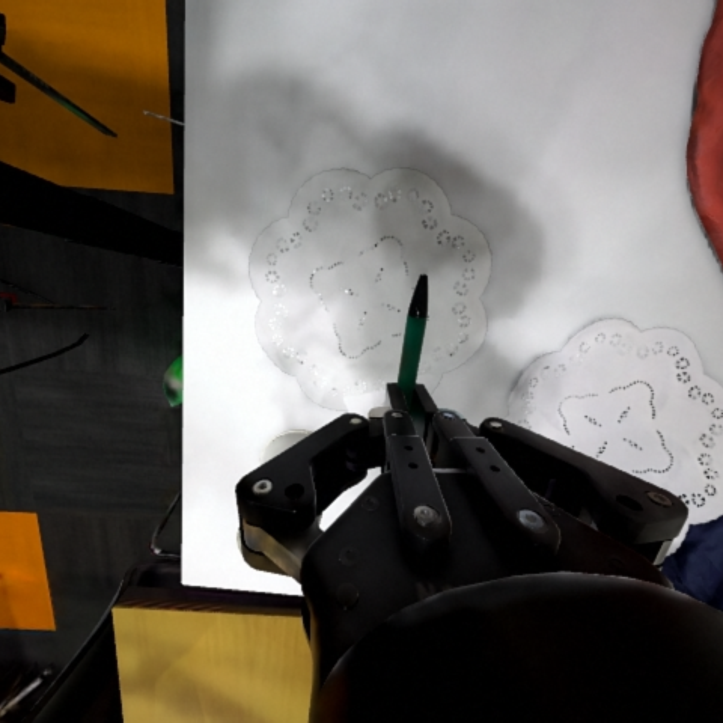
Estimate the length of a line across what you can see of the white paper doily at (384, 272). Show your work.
Physical span ≈ 23.4 cm
Edge pixels: (280, 369), (451, 211)
Apparent span = sqrt((451 - 280)^2 + (369 - 211)^2) = 233 px
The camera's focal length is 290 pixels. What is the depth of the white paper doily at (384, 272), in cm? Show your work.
Distance = focal length * physical span / apparent span = 290 * 23.4 / 233 = 29.1 cm
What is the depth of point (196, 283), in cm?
29.4
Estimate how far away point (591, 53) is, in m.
0.257
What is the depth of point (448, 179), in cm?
27.7
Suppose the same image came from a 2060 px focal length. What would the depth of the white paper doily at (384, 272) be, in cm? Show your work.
Distance = focal length * physical span / apparent span = 2060 * 23.4 / 233 = 206.9 cm
